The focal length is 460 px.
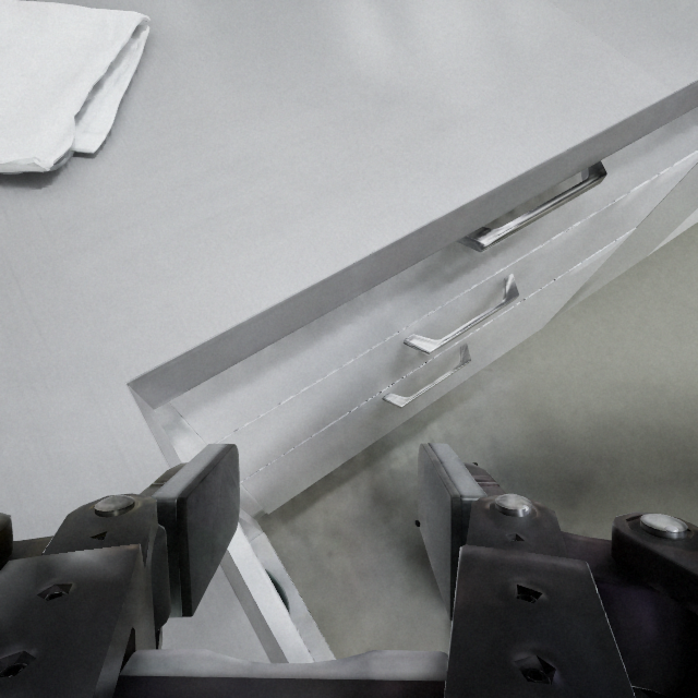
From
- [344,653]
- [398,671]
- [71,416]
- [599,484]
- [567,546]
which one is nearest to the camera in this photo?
[398,671]

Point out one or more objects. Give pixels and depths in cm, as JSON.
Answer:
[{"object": "drawer", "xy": [591, 232], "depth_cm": 66.1}]

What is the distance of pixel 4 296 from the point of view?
221mm

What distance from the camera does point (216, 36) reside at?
0.318m

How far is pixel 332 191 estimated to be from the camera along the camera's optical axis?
0.263m

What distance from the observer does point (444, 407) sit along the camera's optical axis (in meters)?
1.193

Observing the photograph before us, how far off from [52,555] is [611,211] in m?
0.728

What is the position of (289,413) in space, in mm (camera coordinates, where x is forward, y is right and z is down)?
(493, -64, 70)

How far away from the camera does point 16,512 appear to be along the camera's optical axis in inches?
7.12

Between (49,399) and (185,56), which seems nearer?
(49,399)

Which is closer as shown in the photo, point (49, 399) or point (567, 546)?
point (567, 546)

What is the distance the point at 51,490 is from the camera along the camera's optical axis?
18.5cm

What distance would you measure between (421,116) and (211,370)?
0.208 metres

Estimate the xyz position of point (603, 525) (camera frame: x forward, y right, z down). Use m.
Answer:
(1.091, 0.605, 0.419)

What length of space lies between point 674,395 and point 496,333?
749mm

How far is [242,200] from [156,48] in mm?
147

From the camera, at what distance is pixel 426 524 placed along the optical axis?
10.2 centimetres

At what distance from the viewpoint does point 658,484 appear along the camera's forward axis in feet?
3.745
